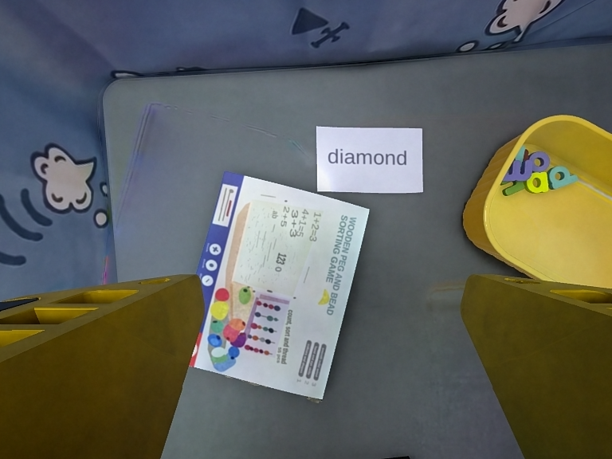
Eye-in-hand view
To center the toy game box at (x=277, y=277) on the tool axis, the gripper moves 38 millimeters left and 123 millimeters down.
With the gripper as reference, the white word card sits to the right.
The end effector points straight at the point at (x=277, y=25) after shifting 35 millimeters left and 117 millimeters up.
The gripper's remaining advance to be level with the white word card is 281 millimeters.
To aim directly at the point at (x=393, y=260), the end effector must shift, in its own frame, down.
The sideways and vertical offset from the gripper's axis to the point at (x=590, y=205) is 326 millimeters right and 62 millimeters down.
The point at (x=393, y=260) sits 283 millimeters from the gripper's fingertips.
